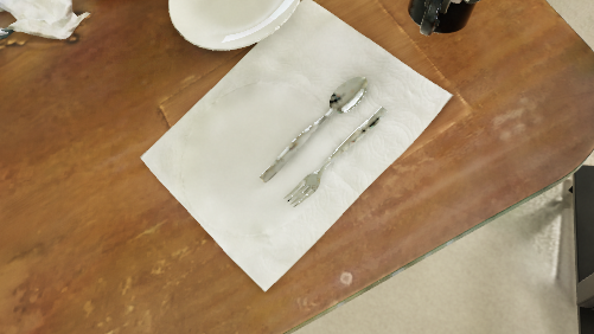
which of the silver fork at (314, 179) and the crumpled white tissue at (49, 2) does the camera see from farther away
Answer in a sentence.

The crumpled white tissue lies farther out.

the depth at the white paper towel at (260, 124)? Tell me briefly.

Estimated at 75.2 cm.

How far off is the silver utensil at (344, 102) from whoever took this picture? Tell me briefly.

73.2 cm from the camera.

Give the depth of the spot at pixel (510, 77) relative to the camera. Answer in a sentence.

That's 69.3 cm.

